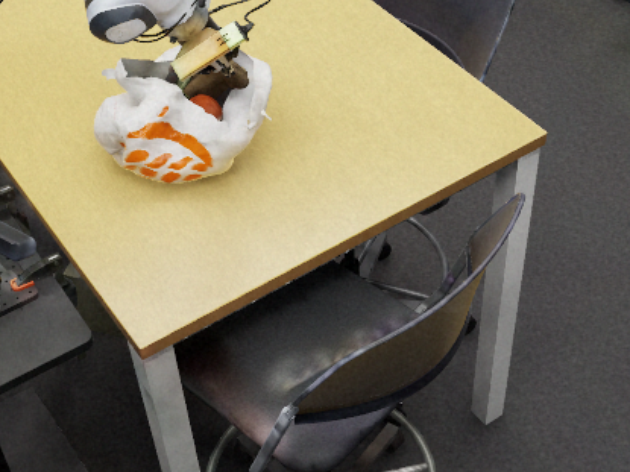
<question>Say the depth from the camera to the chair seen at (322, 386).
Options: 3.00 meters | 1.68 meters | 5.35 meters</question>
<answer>1.68 meters</answer>
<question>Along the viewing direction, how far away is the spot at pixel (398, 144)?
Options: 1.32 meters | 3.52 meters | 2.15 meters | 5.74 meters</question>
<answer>2.15 meters</answer>
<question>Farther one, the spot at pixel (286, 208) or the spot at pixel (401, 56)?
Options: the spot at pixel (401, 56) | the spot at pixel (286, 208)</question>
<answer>the spot at pixel (401, 56)</answer>
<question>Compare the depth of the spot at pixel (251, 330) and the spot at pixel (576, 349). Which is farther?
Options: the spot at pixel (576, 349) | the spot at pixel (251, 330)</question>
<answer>the spot at pixel (576, 349)</answer>
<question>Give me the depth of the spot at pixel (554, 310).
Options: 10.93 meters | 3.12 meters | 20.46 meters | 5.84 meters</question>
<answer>3.12 meters</answer>
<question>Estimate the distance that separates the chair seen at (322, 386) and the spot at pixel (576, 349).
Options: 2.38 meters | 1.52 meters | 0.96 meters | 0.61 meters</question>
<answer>1.52 meters</answer>
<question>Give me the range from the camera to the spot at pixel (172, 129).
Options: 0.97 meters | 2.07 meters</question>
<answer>2.07 meters</answer>
